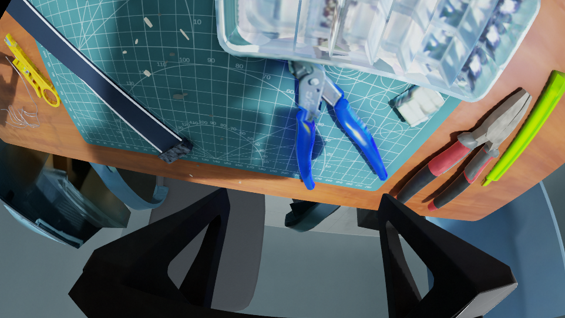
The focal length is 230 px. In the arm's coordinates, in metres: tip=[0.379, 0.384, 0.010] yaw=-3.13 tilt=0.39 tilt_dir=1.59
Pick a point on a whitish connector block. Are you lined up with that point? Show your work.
Whitish connector block: at (407, 104)
Where the gripper would land: (306, 137)
Gap right in the picture ≈ 0.058 m
Gap up in the picture ≈ 0.028 m
Picture right, in the arm's axes = (cos(yaw), sin(yaw)) = (cos(-3.13), sin(-3.13)) = (-1.000, -0.012)
Picture up, in the arm's axes = (-sin(yaw), cos(yaw)) = (0.012, -1.000)
Move = gap right × picture right + gap up × picture up = 0.058 × (-1.000, -0.012) + 0.028 × (0.012, -1.000) = (-0.058, -0.029) m
Target = tip + move = (0.379, 0.384) + (-0.058, -0.029) = (0.321, 0.355) m
Distance to move = √((-0.058)² + (-0.029)²) = 0.065 m
Lined up (within 0.02 m)? 0.065 ≥ 0.02, so no
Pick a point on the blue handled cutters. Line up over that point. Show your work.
Blue handled cutters: at (313, 91)
Where the gripper would land: (306, 137)
Gap right in the picture ≈ 0.003 m
Gap up in the picture ≈ 0.031 m
Picture right, in the arm's axes = (cos(yaw), sin(yaw)) = (cos(-3.13), sin(-3.13)) = (-1.000, -0.012)
Picture up, in the arm's axes = (-sin(yaw), cos(yaw)) = (0.012, -1.000)
Move = gap right × picture right + gap up × picture up = 0.003 × (-1.000, -0.012) + 0.031 × (0.012, -1.000) = (-0.003, -0.031) m
Target = tip + move = (0.379, 0.384) + (-0.003, -0.031) = (0.376, 0.353) m
Distance to move = √((-0.003)² + (-0.031)²) = 0.031 m
Lined up before the move (within 0.02 m)? 0.031 ≥ 0.02, so no
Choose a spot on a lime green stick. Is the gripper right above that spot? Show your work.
Lime green stick: at (551, 94)
Where the gripper would land: (306, 137)
Gap right in the picture ≈ 0.175 m
Gap up in the picture ≈ 0.065 m
Picture right, in the arm's axes = (cos(yaw), sin(yaw)) = (cos(-3.13), sin(-3.13)) = (-1.000, -0.012)
Picture up, in the arm's axes = (-sin(yaw), cos(yaw)) = (0.012, -1.000)
Move = gap right × picture right + gap up × picture up = 0.175 × (-1.000, -0.012) + 0.065 × (0.012, -1.000) = (-0.174, -0.067) m
Target = tip + move = (0.379, 0.384) + (-0.174, -0.067) = (0.205, 0.317) m
Distance to move = √((-0.174)² + (-0.067)²) = 0.186 m
Lined up (within 0.02 m)? 0.186 ≥ 0.02, so no
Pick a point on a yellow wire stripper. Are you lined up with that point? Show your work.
Yellow wire stripper: at (59, 101)
Where the gripper would land: (306, 137)
Gap right in the picture ≈ -0.212 m
Gap up in the picture ≈ 0.044 m
Picture right, in the arm's axes = (cos(yaw), sin(yaw)) = (cos(-3.13), sin(-3.13)) = (-1.000, -0.012)
Picture up, in the arm's axes = (-sin(yaw), cos(yaw)) = (0.012, -1.000)
Move = gap right × picture right + gap up × picture up = -0.212 × (-1.000, -0.012) + 0.044 × (0.012, -1.000) = (0.213, -0.041) m
Target = tip + move = (0.379, 0.384) + (0.213, -0.041) = (0.592, 0.343) m
Distance to move = √(0.213² + (-0.041)²) = 0.217 m
Lined up (within 0.02 m)? 0.217 ≥ 0.02, so no
